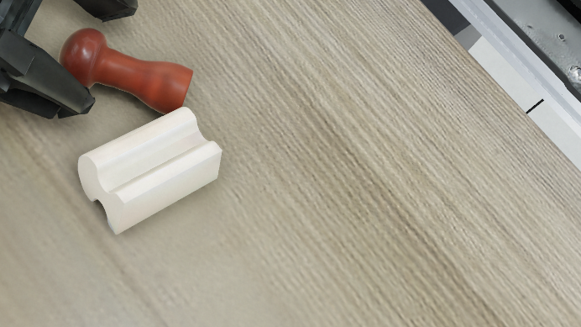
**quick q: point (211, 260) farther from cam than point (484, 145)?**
nope

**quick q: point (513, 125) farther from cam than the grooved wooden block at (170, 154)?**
yep

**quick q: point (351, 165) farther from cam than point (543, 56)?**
nope

